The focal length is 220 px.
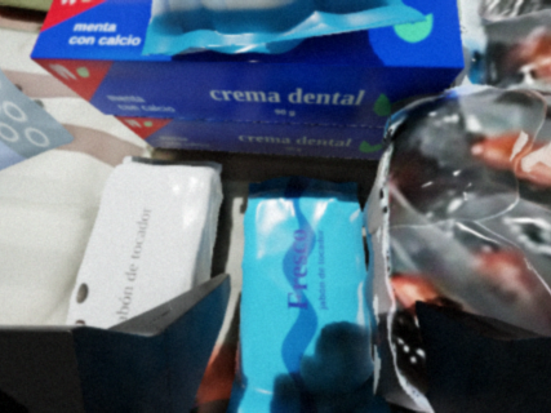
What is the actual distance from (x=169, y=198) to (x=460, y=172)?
0.115 metres

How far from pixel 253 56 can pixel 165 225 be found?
0.079 m

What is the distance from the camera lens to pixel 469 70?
86 millimetres

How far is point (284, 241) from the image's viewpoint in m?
0.104

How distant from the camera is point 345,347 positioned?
91 mm

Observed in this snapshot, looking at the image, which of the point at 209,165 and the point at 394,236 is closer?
the point at 394,236

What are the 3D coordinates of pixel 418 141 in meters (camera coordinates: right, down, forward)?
(0.046, -0.021, 0.069)

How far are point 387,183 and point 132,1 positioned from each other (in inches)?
4.62

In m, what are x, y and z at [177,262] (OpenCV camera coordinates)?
(-0.044, 0.025, 0.098)

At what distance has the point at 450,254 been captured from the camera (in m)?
0.065

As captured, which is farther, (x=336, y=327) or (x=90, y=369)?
(x=336, y=327)

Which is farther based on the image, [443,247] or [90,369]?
[443,247]

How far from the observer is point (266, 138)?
0.118 m

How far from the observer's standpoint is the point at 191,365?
6.8 cm

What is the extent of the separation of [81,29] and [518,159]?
6.14 inches

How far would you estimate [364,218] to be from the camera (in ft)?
0.305

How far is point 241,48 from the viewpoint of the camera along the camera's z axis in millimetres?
61
